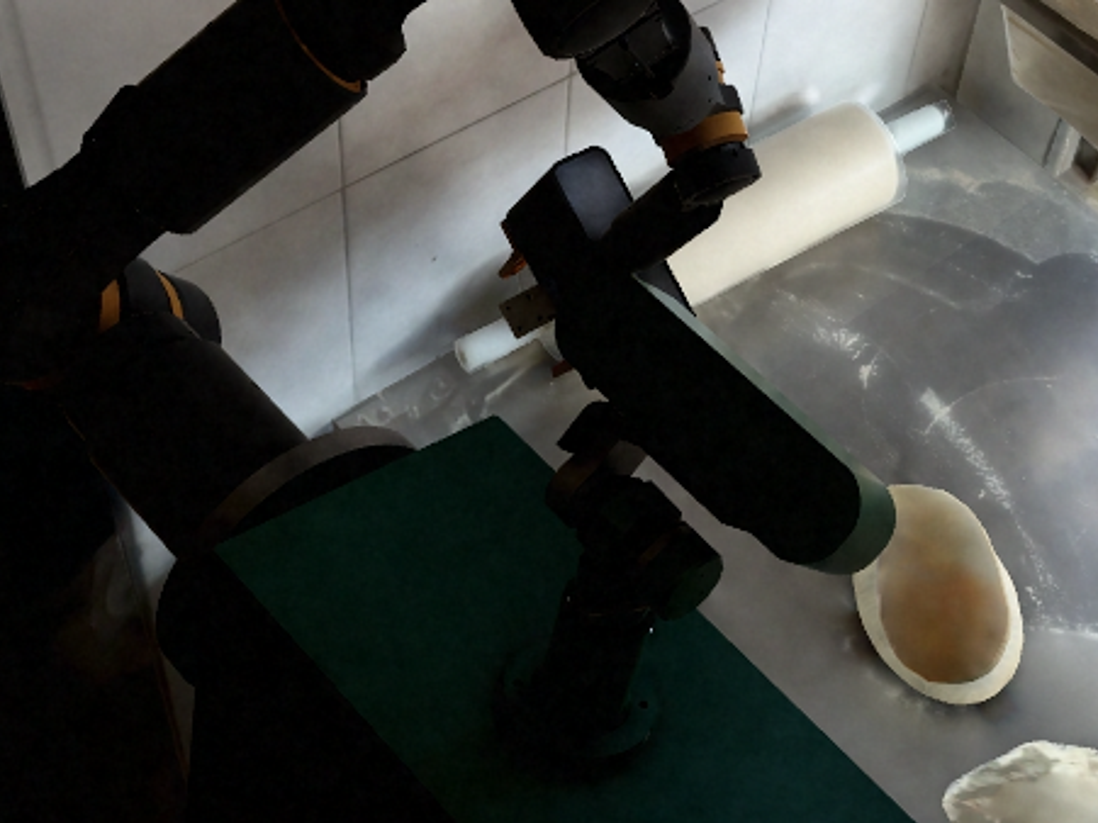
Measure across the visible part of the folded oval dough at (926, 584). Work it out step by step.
Physical span ≈ 8.7 cm
Opposite edges: (876, 584), (1005, 584)
Span in pixels = 1005 − 876 = 129 px
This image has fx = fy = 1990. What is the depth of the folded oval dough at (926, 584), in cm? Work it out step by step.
Distance from the camera = focal length × physical span / span in pixels = 1990 × 8.7 / 129 = 134.2 cm
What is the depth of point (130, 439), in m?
1.023
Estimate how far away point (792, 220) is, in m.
1.553
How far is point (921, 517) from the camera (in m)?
1.391
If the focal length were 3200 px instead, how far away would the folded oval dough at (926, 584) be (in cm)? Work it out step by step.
Distance from the camera = focal length × physical span / span in pixels = 3200 × 8.7 / 129 = 215.8 cm
